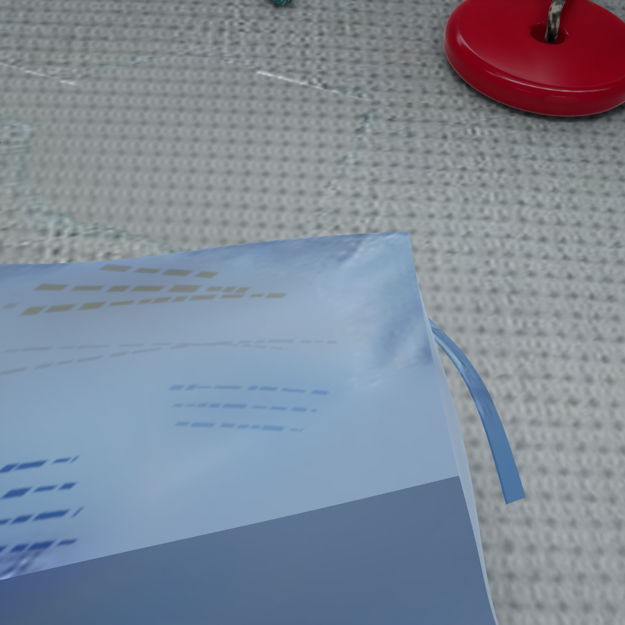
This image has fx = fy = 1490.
viewer distance to pixel 567,20: 73.1 cm.
viewer distance to pixel 486,393: 48.3 cm.
distance camera to pixel 372,521: 40.5 cm.
front-most of pixel 156,464, pixel 388,274: Pixel 156,464.
pixel 9,315 z-depth: 42.5 cm.
pixel 419,308 observed depth: 46.6 cm.
dist pixel 486,393 to pixel 567,20: 30.9 cm.
